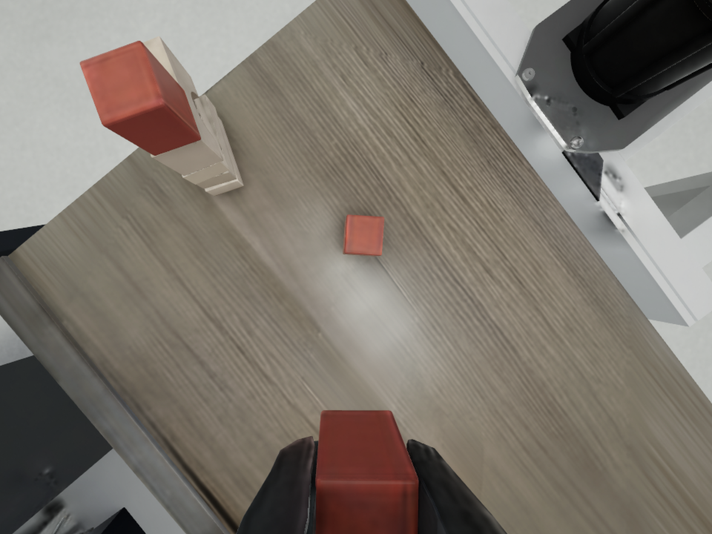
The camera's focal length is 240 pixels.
end effector lateral offset to the pale wooden block seen at (227, 186) (centimeters; positive means right):
-9.7
side shift to align with the red cube seen at (133, 93) (centimeters; use signs: + is right):
-9.5
end effector to the pale wooden block seen at (227, 186) axial (centimeters):
11.8
forward gap from the jaw tips along the tool axis to the red cube seen at (133, 93) (centimeters):
2.2
